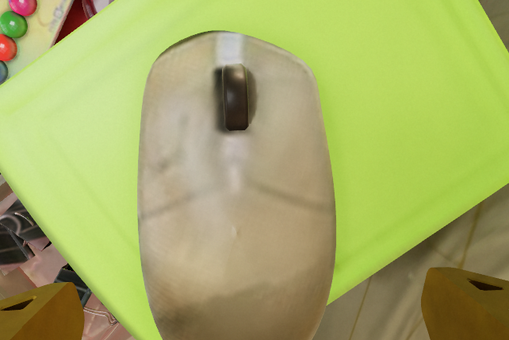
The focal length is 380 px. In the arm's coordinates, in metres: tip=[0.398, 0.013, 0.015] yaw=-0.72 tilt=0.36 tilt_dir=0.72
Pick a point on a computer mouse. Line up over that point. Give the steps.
Computer mouse: at (201, 230)
Where the gripper would land: (248, 264)
Offset right in the picture ≈ -0.012 m
Offset up in the picture ≈ 0.009 m
Picture right, in the arm's axes = (cos(yaw), sin(yaw)) = (cos(-0.72), sin(-0.72)) = (0.752, -0.659)
Picture up, in the arm's axes = (-sin(yaw), cos(yaw)) = (0.659, 0.752)
Move = offset right × picture right + offset up × picture up = -0.012 × (0.752, -0.659) + 0.009 × (0.659, 0.752) = (-0.003, 0.015) m
Goal = tip + move = (0.398, 0.013) + (-0.003, 0.015) = (0.395, 0.028) m
Distance to move = √((-0.003)² + 0.015²) = 0.015 m
Lined up to begin with (within 0.02 m)? 0.015 < 0.02, so yes
